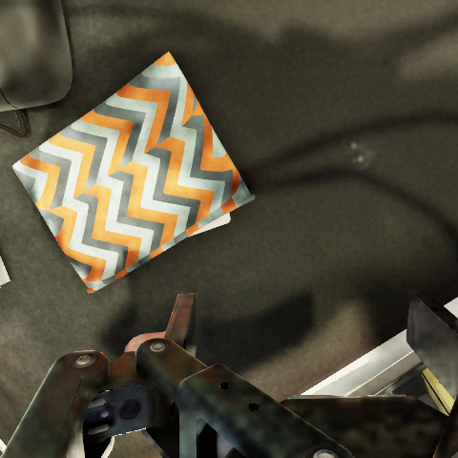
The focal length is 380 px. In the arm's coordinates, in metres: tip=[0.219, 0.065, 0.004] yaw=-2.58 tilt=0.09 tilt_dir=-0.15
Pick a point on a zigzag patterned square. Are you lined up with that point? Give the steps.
Zigzag patterned square: at (100, 178)
Going straight down, the gripper lands at: (289, 274)
Offset right in the picture ≈ -0.096 m
Offset up in the picture ≈ 0.052 m
Picture right, in the arm's axes = (cos(yaw), sin(yaw)) = (cos(-2.58), sin(-2.58)) = (-0.846, -0.533)
Picture up, in the arm's axes = (-sin(yaw), cos(yaw)) = (0.533, -0.846)
Move = offset right × picture right + offset up × picture up = -0.096 × (-0.846, -0.533) + 0.052 × (0.533, -0.846) = (0.109, 0.007) m
Target = tip + move = (0.219, 0.065) + (0.109, 0.007) = (0.328, 0.072) m
Distance to move = √(0.109² + 0.007²) = 0.109 m
Lined up (within 0.02 m)? 0.109 ≥ 0.02, so no
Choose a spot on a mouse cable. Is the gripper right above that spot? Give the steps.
Mouse cable: at (22, 132)
Going straight down, the gripper lands at: (289, 274)
Offset right in the picture ≈ -0.138 m
Offset up in the picture ≈ 0.075 m
Picture right, in the arm's axes = (cos(yaw), sin(yaw)) = (cos(-2.58), sin(-2.58)) = (-0.846, -0.533)
Picture up, in the arm's axes = (-sin(yaw), cos(yaw)) = (0.533, -0.846)
Move = offset right × picture right + offset up × picture up = -0.138 × (-0.846, -0.533) + 0.075 × (0.533, -0.846) = (0.157, 0.010) m
Target = tip + move = (0.219, 0.065) + (0.157, 0.010) = (0.376, 0.075) m
Distance to move = √(0.157² + 0.010²) = 0.157 m
Lined up (within 0.02 m)? 0.157 ≥ 0.02, so no
